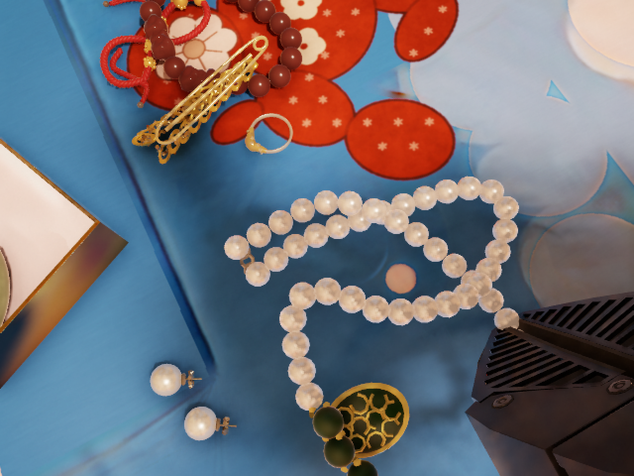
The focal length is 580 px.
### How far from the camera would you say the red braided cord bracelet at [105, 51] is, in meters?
0.306

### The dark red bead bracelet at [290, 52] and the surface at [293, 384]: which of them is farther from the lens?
dark red bead bracelet at [290, 52]

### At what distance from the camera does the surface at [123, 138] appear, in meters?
0.299

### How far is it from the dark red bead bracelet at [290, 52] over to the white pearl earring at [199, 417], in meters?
0.177

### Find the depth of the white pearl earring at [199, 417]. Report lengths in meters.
0.240

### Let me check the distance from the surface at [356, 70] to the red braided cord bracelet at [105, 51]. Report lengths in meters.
0.131

